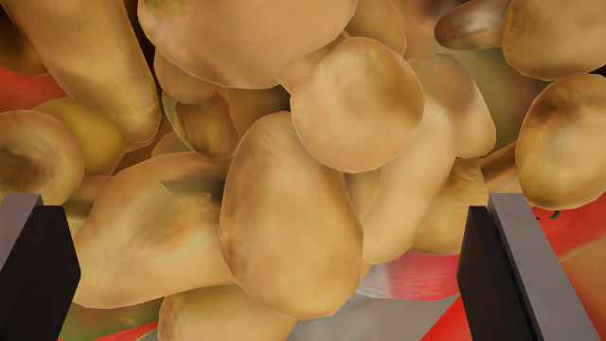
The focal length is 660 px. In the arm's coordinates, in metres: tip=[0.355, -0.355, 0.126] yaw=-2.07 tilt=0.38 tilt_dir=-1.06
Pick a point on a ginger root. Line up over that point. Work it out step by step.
Ginger root: at (276, 245)
Where the gripper would land: (215, 114)
Offset right in the image ≈ 0.009 m
Offset up in the image ≈ -0.023 m
Image right, in the arm's axes = (cos(yaw), sin(yaw)) = (cos(-2.07), sin(-2.07)) = (-0.479, -0.878)
Image up, in the arm's axes = (-sin(yaw), cos(yaw)) = (0.878, -0.479)
Move = offset right × image right + offset up × image up = 0.009 × (-0.479, -0.878) + (-0.023) × (0.878, -0.479) = (-0.025, 0.003) m
New position = tip + move = (0.355, -0.355) + (-0.025, 0.003) = (0.330, -0.352) m
Length of the move = √((-0.025)² + 0.003²) = 0.025 m
Lined up to begin with (within 0.02 m)? 0.025 ≥ 0.02, so no
